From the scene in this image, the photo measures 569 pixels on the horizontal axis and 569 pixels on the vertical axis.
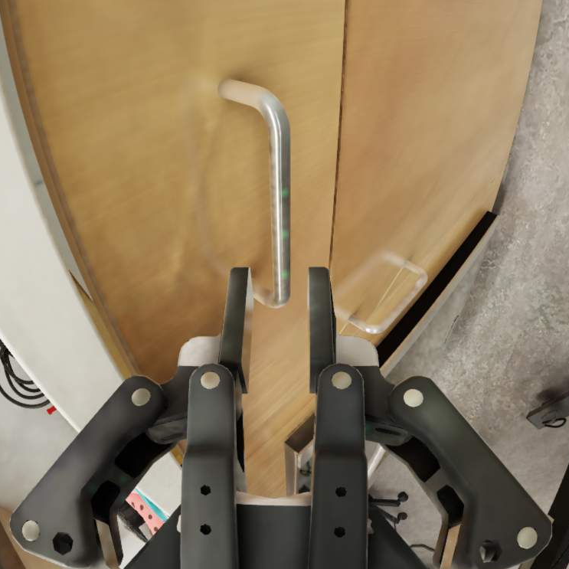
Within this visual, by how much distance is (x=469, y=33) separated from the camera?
28.0 centimetres

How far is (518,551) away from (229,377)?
0.084 meters

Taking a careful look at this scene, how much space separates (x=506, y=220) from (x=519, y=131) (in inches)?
8.78

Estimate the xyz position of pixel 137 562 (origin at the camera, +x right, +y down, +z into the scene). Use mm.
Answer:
(-33, 64, 73)

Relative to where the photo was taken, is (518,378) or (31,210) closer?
(31,210)

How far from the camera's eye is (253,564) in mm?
73

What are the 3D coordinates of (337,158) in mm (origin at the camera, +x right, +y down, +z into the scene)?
(31, -73, 225)

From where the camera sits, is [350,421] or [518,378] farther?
[518,378]

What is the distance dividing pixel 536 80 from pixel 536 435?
110.0 centimetres

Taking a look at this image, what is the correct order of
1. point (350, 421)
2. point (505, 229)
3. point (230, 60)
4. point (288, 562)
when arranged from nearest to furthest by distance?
point (288, 562) → point (350, 421) → point (230, 60) → point (505, 229)

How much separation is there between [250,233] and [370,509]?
14.0 centimetres

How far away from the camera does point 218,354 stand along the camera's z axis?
0.114m

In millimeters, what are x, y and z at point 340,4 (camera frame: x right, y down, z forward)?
(26, -130, 155)

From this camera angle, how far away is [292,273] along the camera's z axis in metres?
0.245

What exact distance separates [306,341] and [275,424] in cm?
10.7

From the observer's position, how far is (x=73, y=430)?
1.015 meters

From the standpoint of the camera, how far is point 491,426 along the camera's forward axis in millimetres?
1247

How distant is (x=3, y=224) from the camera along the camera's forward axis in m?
0.085

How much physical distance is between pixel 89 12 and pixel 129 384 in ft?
0.344

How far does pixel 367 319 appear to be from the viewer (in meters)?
0.413

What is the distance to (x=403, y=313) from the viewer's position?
1.740 feet

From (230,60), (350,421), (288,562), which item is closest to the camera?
(288,562)
